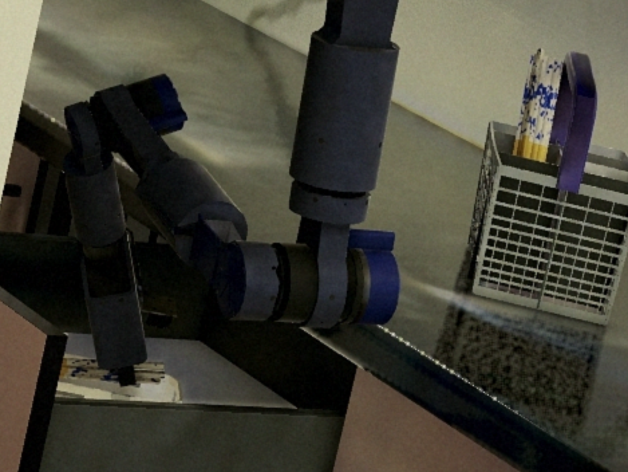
Comparing how far point x=28, y=258 and point x=374, y=260 are from the camera, the nearer is point x=374, y=260.
Comparing how far point x=46, y=311 and point x=146, y=460 are from the camera, the nearer is point x=146, y=460.
The depth of the grey cutlery basket at x=516, y=233 is 3.45m.
The estimated distance from point x=322, y=221 to the grey cutlery basket at x=516, y=233 is 0.46m.
The range from the camera to point x=118, y=105 is 3.30m.
The distance from the camera to point x=322, y=221 comes out to 3.03m.
In the real scene, point x=46, y=311 and point x=595, y=244 are separated by 0.62m, point to point.
